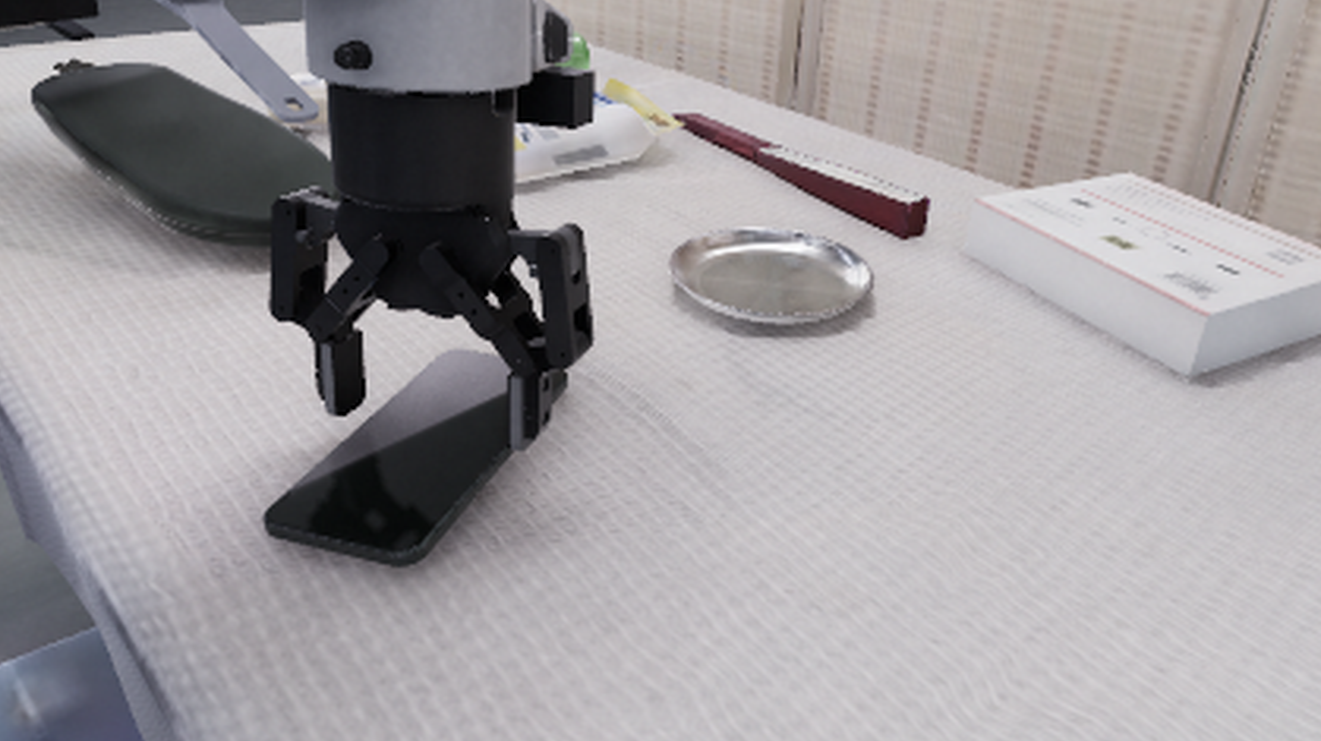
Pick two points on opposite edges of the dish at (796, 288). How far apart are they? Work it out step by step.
Actual span ≈ 13.6 cm
Edge pixels: (672, 274), (873, 274)
Span in the image = 873 - 672 = 201 px
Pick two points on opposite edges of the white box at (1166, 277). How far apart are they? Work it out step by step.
Actual span ≈ 23.9 cm
Edge pixels: (974, 202), (1314, 336)
Span in the image = sqrt((1314 - 974)^2 + (336 - 202)^2) = 365 px
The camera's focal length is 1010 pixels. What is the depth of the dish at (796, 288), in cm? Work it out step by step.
Depth = focal length * actual span / span in the image = 1010 * 13.6 / 201 = 68.3 cm
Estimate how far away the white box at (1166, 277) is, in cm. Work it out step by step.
Depth = focal length * actual span / span in the image = 1010 * 23.9 / 365 = 66.1 cm
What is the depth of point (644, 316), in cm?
63.0
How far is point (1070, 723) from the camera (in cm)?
36.8
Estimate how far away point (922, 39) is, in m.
1.104
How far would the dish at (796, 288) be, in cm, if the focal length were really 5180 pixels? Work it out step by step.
Depth = focal length * actual span / span in the image = 5180 * 13.6 / 201 = 350.5 cm
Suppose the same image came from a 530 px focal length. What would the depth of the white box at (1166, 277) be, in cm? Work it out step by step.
Depth = focal length * actual span / span in the image = 530 * 23.9 / 365 = 34.7 cm
